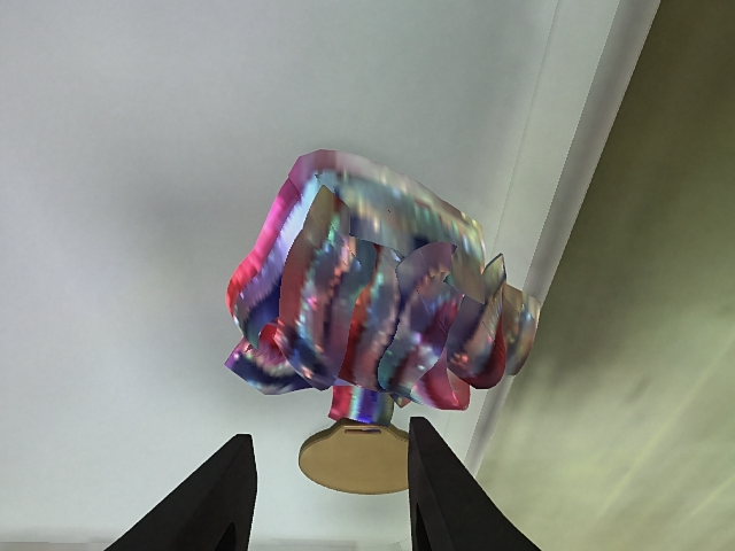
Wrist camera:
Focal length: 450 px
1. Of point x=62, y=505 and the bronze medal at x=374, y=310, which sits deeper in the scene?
point x=62, y=505
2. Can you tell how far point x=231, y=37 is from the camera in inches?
2.5
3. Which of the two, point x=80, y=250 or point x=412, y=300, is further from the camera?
point x=80, y=250
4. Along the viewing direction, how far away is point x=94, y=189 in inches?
3.1
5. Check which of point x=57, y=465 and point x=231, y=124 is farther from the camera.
point x=57, y=465
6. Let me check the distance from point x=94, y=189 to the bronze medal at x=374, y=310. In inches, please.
2.2
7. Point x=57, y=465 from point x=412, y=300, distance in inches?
5.5
